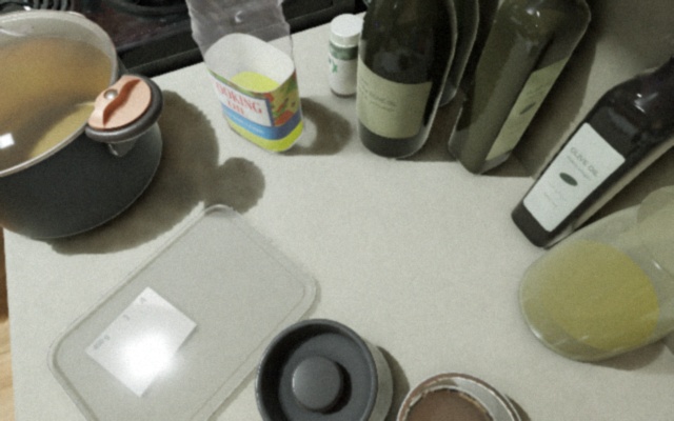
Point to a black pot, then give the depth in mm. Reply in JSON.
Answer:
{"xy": [121, 132], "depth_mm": 364}

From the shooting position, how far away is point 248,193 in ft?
1.642

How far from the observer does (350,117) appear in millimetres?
554

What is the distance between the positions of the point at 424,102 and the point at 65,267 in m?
0.435

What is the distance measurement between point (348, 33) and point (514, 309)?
361mm

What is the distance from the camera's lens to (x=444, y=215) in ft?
1.581

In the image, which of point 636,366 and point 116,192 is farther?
point 116,192

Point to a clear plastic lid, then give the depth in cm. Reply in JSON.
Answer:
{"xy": [123, 340], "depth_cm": 41.5}

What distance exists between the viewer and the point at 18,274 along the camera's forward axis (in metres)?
0.456

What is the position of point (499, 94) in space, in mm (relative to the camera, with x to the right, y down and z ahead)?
(157, -112, 395)

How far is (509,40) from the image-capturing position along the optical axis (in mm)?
355

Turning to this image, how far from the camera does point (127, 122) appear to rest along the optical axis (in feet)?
1.201

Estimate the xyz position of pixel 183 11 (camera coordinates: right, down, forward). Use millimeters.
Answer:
(-222, -289, 593)

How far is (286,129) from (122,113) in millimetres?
181

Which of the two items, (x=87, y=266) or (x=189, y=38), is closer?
(x=87, y=266)

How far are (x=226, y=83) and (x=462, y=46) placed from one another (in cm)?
27.0

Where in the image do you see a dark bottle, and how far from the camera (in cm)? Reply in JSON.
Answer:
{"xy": [418, 28], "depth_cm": 35.7}

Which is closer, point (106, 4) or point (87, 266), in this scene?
point (87, 266)

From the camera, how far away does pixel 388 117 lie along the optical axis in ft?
1.468

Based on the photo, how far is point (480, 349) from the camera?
41.0 centimetres

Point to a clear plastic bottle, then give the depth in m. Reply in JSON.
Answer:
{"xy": [240, 27], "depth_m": 0.365}
